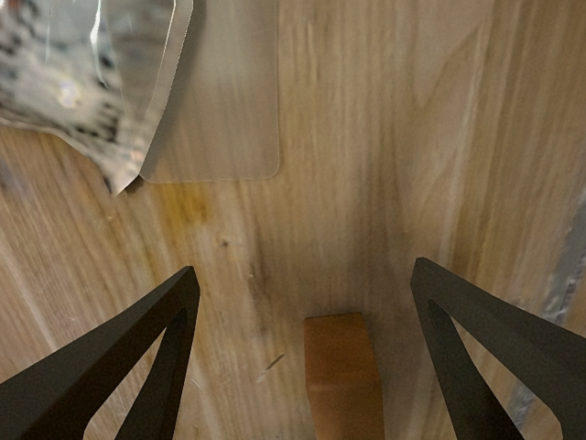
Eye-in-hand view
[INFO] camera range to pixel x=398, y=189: 17.0 centimeters
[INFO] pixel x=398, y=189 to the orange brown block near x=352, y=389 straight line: 11.1 centimeters
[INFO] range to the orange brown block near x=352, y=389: 15.8 centimeters
